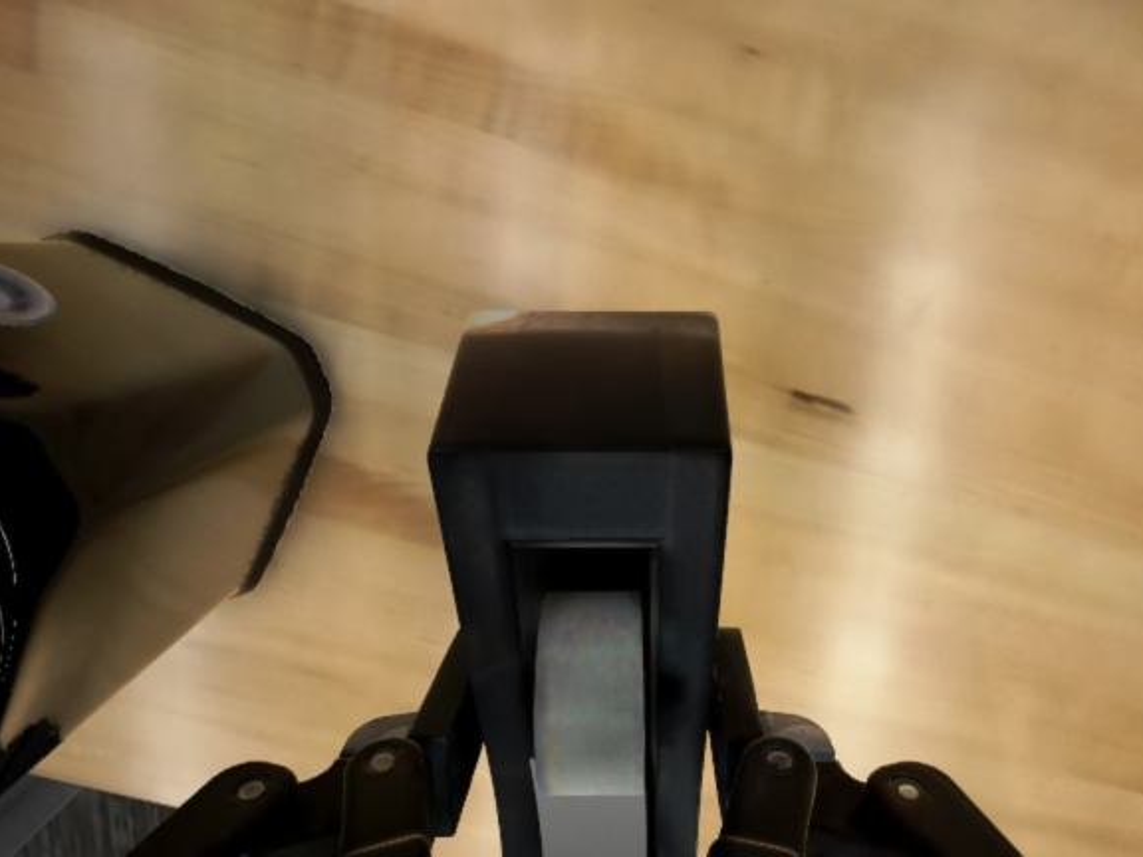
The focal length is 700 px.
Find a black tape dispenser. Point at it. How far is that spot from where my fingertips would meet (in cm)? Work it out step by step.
Where the fingertips would meet: at (598, 661), depth ~ 16.1 cm
Black tape dispenser: at (594, 467), depth ~ 10.8 cm
Forward = object depth - fingertip depth = 10.8 - 16.1 = -5.3 cm
Right of the fingertips ~ 0.2 cm
Down from the fingertips ~ -4.8 cm
Straight-line distance = sqrt(forward**2 + right**2 + down**2) = sqrt((-5.3)**2 + 0.2**2 + (-4.8)**2) = 7.2 cm
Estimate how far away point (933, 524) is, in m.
0.278
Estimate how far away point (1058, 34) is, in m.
0.237
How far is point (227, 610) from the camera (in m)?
0.285
